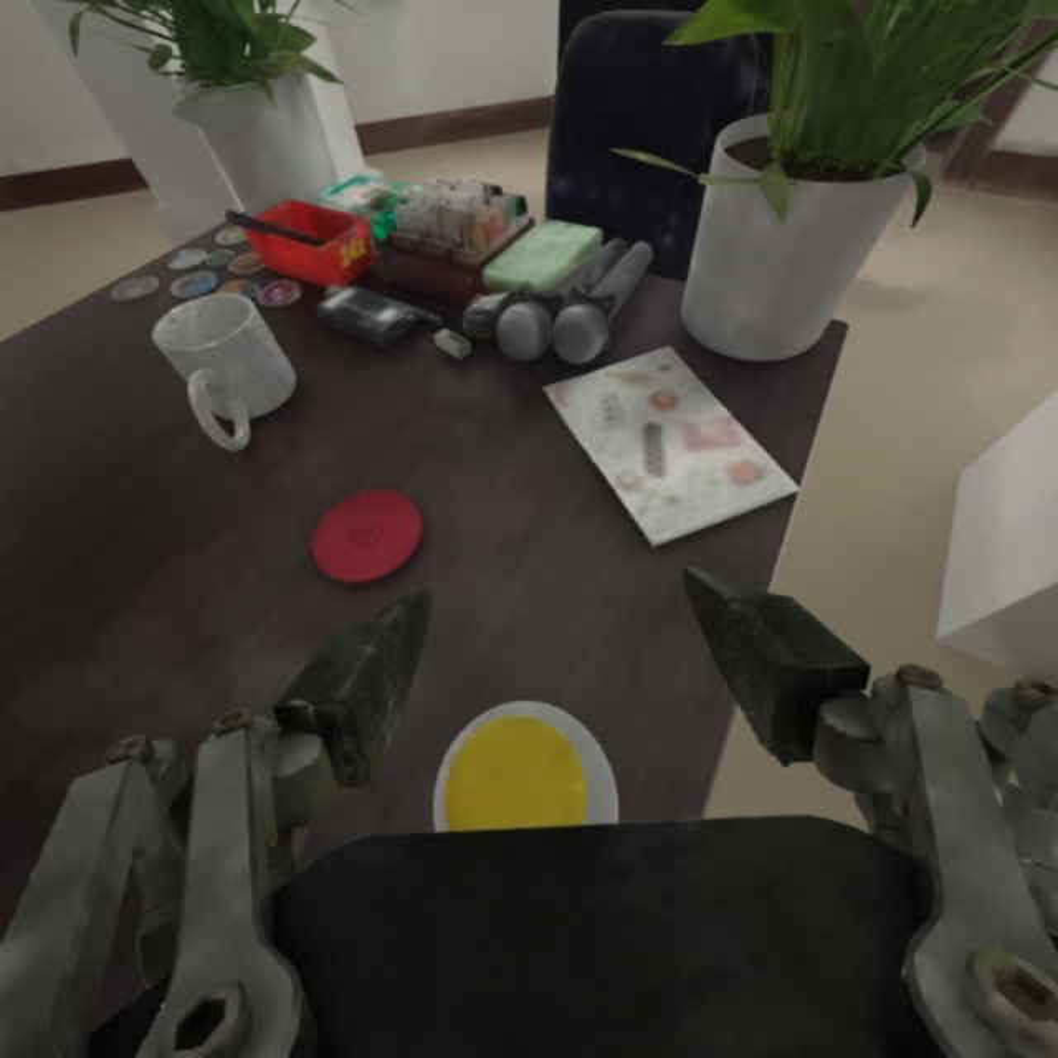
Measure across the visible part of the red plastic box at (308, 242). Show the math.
Actual size ≈ 10.2 cm
Edges: (299, 279), (318, 205)
Size in the image = √((318 − 299)² + (279 − 205)²) = 76 px
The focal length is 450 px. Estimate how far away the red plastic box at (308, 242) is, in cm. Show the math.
Depth = focal length × actual size ÷ size in the image = 450 × 10.2 ÷ 76 = 60.4 cm
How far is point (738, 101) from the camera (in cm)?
68.9
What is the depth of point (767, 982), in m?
0.036
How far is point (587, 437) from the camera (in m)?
0.414
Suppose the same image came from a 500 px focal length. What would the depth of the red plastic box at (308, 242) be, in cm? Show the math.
Depth = focal length × actual size ÷ size in the image = 500 × 10.2 ÷ 76 = 67.1 cm
